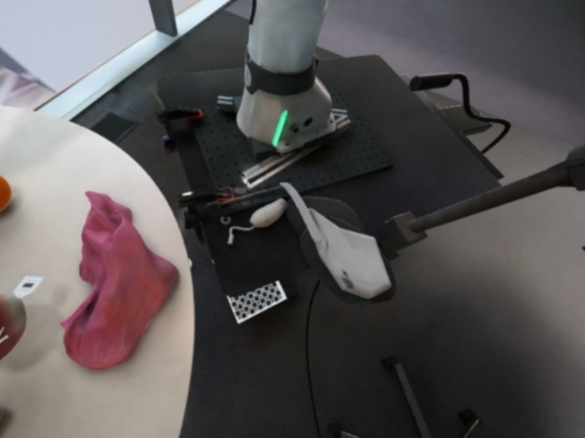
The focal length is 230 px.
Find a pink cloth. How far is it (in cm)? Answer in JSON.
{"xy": [128, 259], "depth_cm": 32.1}
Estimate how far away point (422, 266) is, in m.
1.29
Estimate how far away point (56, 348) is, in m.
0.33
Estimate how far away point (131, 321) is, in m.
0.33
